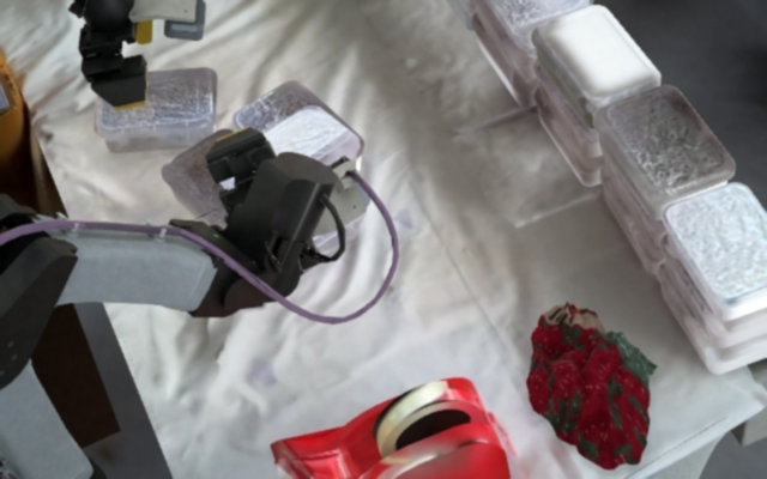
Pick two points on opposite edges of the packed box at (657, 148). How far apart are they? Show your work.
Actual size ≈ 9.8 cm
Edges: (620, 175), (701, 118)
Size in pixels = √((701 − 620)² + (175 − 118)²) = 99 px
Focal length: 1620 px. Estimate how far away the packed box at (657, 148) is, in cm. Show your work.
Depth = focal length × actual size / size in pixels = 1620 × 9.8 / 99 = 160.4 cm
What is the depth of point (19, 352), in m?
1.199
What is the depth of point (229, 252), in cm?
136.9
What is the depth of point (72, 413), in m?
2.362
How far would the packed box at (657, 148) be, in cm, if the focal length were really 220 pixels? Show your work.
Depth = focal length × actual size / size in pixels = 220 × 9.8 / 99 = 21.8 cm
